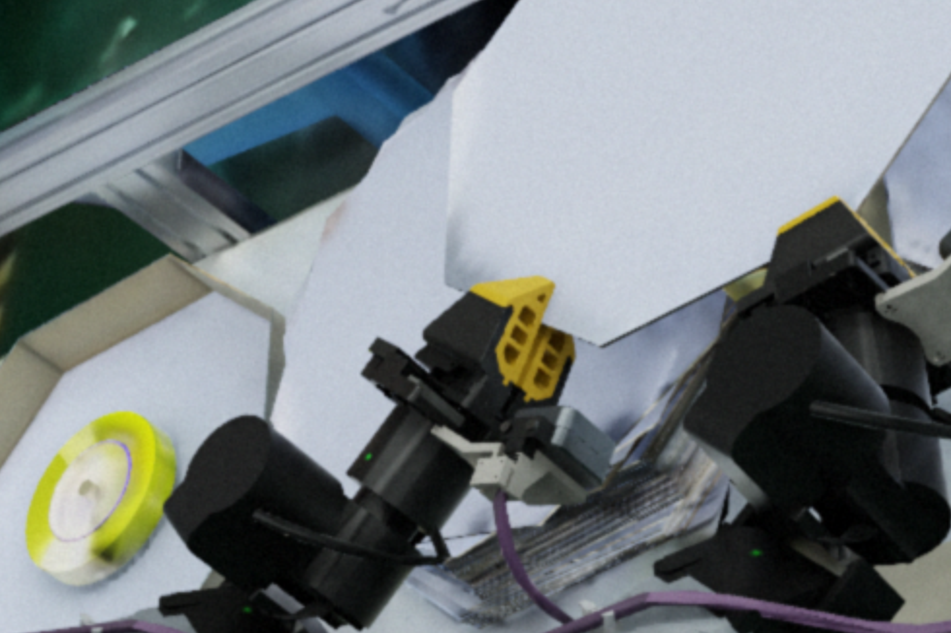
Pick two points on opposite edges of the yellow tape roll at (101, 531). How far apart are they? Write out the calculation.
True size ≈ 12.3 cm
Opposite edges: (49, 574), (151, 422)
Size in pixels = √((151 - 49)² + (574 - 422)²) = 183 px
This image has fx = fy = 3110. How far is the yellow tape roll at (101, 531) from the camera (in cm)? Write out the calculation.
Distance from the camera = focal length · true size / size in pixels = 3110 · 12.3 / 183 = 209.0 cm
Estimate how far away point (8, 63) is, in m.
2.246
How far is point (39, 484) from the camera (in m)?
2.175
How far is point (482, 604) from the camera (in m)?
1.826
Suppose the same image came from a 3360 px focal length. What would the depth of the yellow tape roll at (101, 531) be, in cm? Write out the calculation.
Distance from the camera = focal length · true size / size in pixels = 3360 · 12.3 / 183 = 225.8 cm
